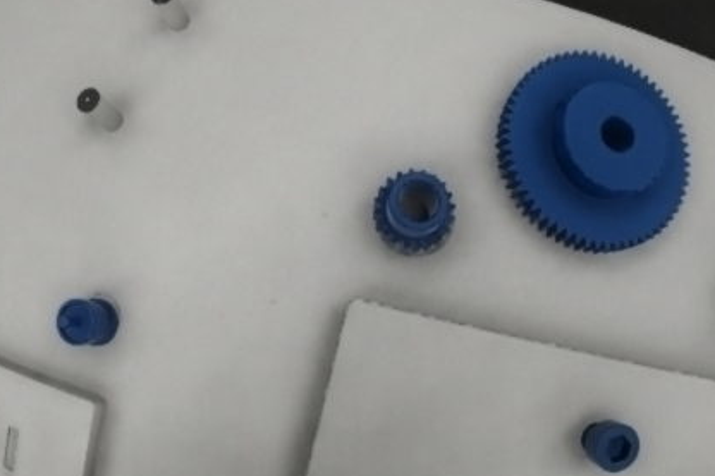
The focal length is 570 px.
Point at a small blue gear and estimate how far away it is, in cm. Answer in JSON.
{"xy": [427, 183], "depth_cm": 14.4}
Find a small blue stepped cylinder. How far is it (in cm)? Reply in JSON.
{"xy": [86, 329], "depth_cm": 14.7}
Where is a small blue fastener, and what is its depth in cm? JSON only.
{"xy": [611, 437], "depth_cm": 12.8}
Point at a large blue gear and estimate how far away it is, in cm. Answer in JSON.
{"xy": [616, 167], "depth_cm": 14.5}
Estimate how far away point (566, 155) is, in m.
0.15
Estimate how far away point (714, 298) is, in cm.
16.1
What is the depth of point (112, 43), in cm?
17.1
